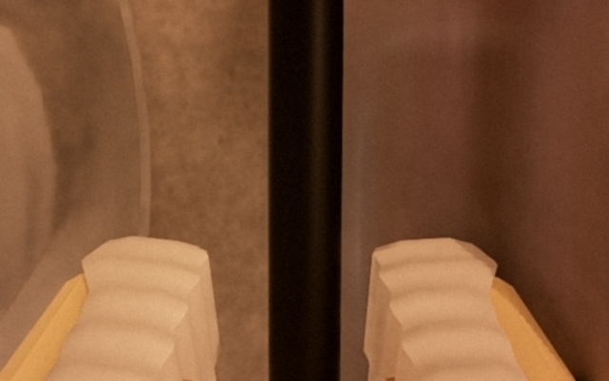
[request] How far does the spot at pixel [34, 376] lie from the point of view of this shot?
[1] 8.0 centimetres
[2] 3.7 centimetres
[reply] 1
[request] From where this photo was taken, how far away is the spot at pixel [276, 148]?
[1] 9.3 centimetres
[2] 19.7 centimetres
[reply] 1
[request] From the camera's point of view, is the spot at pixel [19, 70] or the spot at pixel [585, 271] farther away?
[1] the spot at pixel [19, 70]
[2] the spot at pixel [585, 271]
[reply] 1
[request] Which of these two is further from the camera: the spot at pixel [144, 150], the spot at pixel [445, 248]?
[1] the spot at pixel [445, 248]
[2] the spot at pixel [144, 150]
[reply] 2
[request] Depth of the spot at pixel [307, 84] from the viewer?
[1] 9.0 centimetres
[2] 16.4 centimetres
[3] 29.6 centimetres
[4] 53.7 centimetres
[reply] 1
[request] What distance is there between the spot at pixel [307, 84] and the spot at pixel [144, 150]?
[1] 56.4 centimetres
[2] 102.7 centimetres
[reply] 1
